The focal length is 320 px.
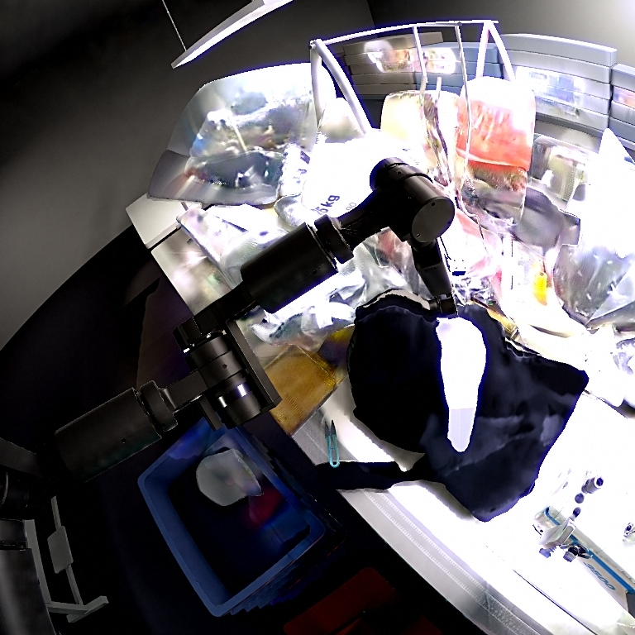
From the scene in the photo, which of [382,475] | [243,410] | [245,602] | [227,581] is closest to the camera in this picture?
[243,410]

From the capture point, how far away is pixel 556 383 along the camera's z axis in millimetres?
533

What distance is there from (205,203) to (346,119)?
1.618 meters

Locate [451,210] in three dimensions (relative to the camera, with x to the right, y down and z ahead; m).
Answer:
(0.141, -0.113, 0.310)

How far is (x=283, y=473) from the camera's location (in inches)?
39.92

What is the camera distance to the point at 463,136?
2.527 feet

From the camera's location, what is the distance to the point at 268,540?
79.8 centimetres

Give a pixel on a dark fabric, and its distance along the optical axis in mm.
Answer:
[391, 403], 638 mm

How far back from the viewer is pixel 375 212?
1.127 ft

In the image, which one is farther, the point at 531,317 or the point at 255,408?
the point at 531,317

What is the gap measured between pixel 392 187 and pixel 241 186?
1480 millimetres

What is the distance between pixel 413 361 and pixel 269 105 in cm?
144.9

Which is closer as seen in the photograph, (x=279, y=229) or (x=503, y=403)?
(x=503, y=403)

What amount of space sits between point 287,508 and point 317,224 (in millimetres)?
849

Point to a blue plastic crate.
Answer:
(162,470)

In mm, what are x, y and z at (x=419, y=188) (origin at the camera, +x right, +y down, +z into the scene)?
(105, -132, 304)

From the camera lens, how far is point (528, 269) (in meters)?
0.768

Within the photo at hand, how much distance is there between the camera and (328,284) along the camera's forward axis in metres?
0.842

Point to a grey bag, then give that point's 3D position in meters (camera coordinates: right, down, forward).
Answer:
[217, 183], at (-0.604, -0.808, 1.772)

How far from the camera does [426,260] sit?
464mm
